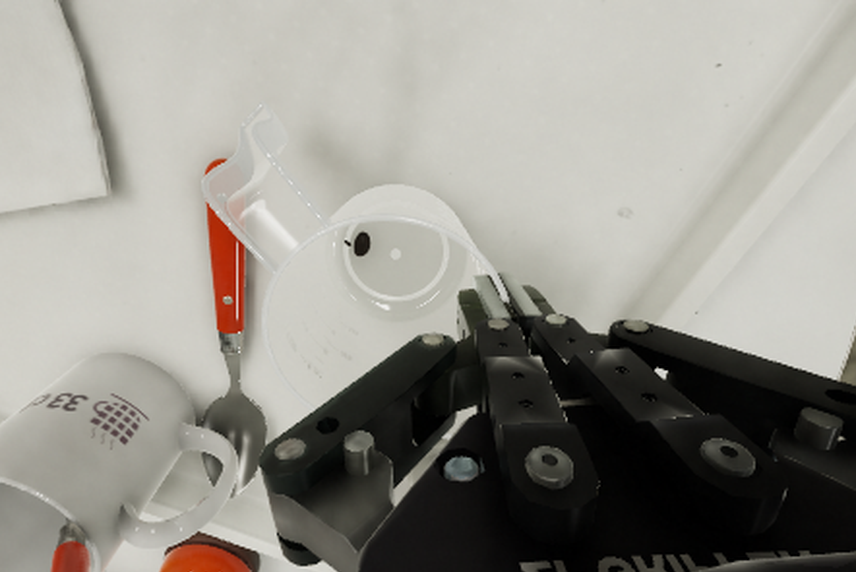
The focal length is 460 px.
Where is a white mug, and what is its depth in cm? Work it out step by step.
Position in the image: (76, 429)
Edges: (15, 413), (120, 546)
Apparent size = sqrt((120 - 15)**2 + (546 - 413)**2) = 169 px
Real size ~ 7.8 cm
Depth = focal length * real size / apparent size = 460 * 7.8 / 169 = 21.2 cm
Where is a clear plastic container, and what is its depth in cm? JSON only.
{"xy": [384, 295], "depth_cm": 23.4}
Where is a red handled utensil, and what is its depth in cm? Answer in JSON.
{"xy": [70, 563], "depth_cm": 16.2}
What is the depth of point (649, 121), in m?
0.192
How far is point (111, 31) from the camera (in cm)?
19.3
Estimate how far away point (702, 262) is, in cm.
19.9
